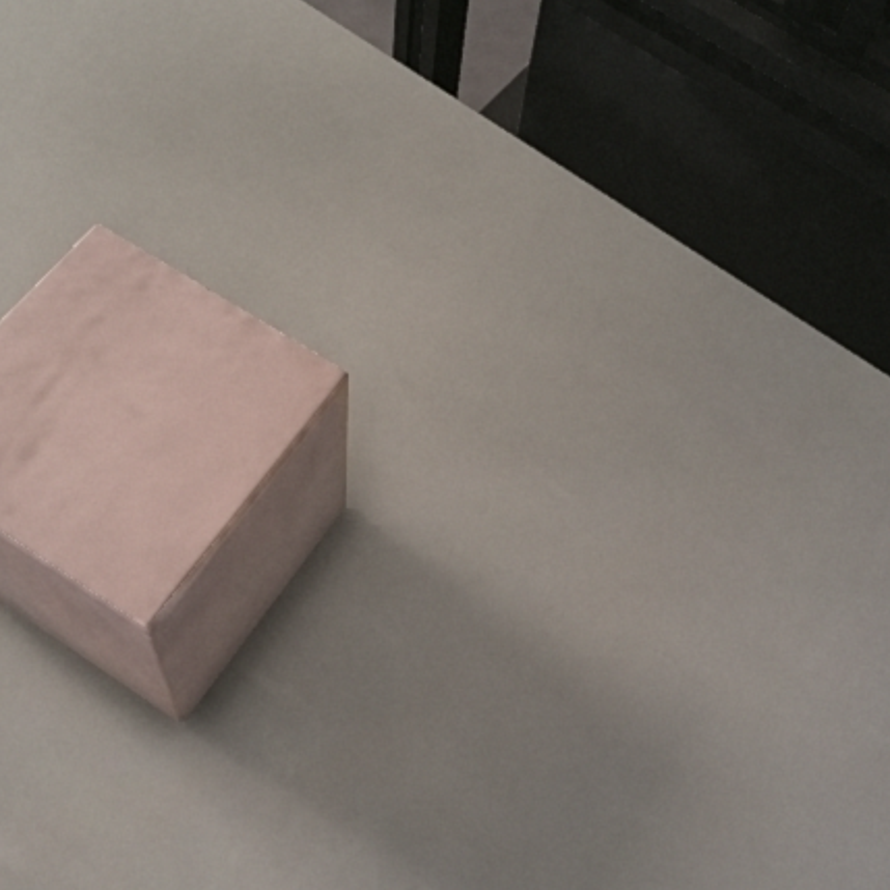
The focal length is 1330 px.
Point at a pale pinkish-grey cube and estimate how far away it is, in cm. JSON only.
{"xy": [177, 455], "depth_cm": 23.5}
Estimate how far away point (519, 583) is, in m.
0.293
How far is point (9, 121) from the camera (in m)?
0.343
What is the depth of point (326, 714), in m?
0.275
